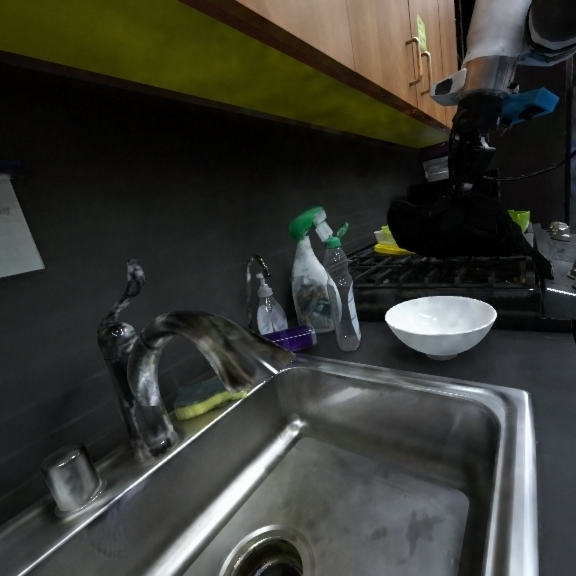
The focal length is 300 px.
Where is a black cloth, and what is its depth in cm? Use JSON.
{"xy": [448, 237], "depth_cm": 62.6}
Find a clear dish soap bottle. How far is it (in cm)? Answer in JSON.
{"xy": [350, 321], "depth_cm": 57.1}
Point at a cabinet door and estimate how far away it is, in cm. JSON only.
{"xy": [451, 47], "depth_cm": 125.1}
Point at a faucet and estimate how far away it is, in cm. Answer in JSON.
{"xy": [158, 440], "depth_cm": 39.7}
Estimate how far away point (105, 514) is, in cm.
33.4
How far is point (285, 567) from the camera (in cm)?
40.0
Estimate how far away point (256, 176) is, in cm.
74.2
